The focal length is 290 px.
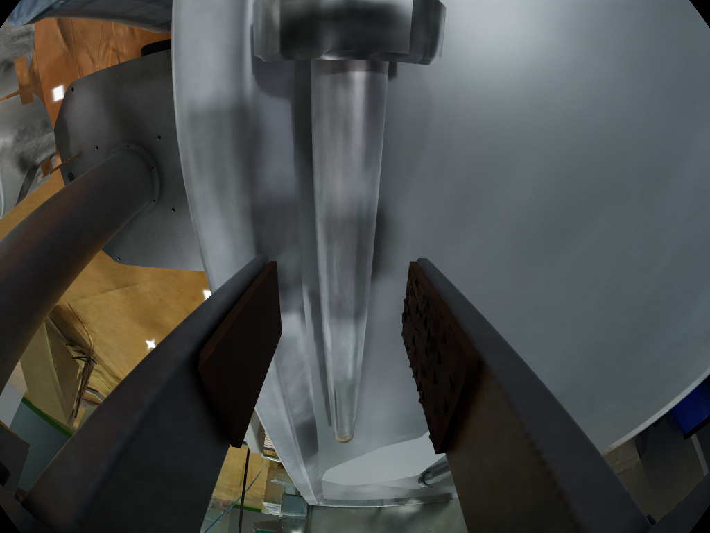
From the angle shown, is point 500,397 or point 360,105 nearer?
point 500,397

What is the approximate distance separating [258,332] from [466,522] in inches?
2.31

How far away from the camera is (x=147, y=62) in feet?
1.314

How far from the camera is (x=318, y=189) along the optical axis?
3.20 inches

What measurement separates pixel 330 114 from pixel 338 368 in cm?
11.6

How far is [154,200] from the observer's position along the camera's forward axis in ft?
1.965

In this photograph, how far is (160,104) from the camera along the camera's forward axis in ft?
1.523

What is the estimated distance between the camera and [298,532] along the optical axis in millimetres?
635

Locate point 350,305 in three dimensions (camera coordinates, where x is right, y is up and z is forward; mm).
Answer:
(-2, -14, 109)

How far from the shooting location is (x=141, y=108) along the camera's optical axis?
46.2 centimetres

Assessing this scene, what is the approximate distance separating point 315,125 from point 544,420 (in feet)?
0.252

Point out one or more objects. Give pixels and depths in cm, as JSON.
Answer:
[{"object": "metal shaft", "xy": [360, 67], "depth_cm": 5.6}, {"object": "flat polygonal sheet", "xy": [358, 468], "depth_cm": 37.7}]

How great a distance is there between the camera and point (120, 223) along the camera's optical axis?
473 mm

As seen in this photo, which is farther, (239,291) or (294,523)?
(294,523)

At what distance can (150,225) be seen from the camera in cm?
65.2

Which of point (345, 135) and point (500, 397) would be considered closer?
point (500, 397)

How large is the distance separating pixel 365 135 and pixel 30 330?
1.756ft

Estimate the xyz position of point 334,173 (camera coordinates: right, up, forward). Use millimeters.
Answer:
(-5, 24, 75)
